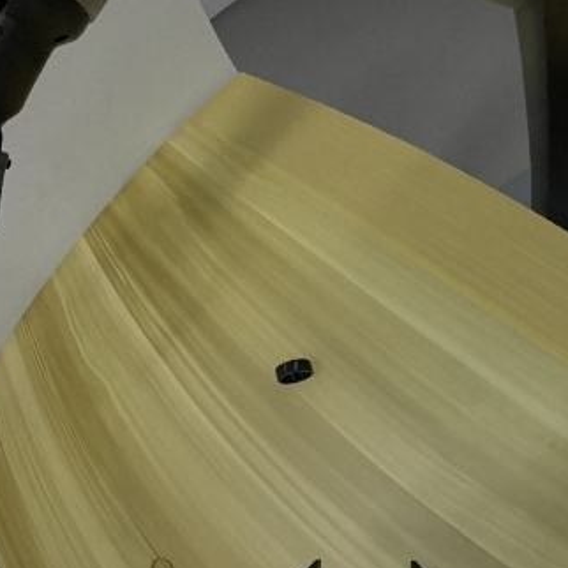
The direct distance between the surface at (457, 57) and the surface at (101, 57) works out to 138.3 centimeters.
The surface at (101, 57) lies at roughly 34.6 centimeters from the camera.
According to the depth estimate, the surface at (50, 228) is 42.1 centimeters from the camera.
